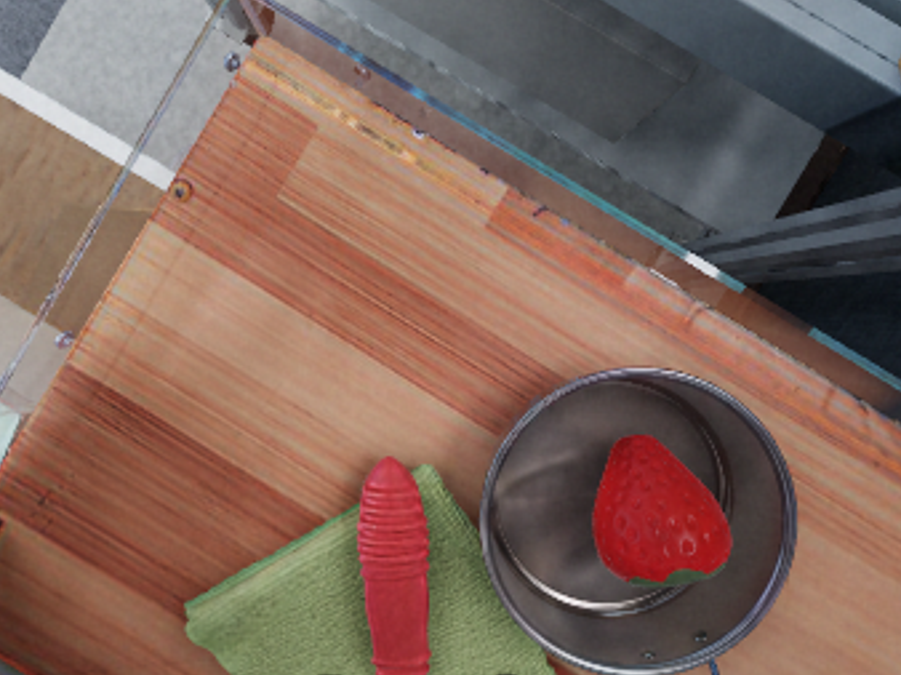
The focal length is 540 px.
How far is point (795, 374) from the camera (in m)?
0.192
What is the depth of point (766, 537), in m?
0.173
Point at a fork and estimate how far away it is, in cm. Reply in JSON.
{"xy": [390, 593], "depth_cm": 17.3}
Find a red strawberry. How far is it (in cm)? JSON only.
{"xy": [643, 529], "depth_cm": 15.7}
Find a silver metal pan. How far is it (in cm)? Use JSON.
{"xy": [619, 633], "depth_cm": 18.3}
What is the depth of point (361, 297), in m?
0.192
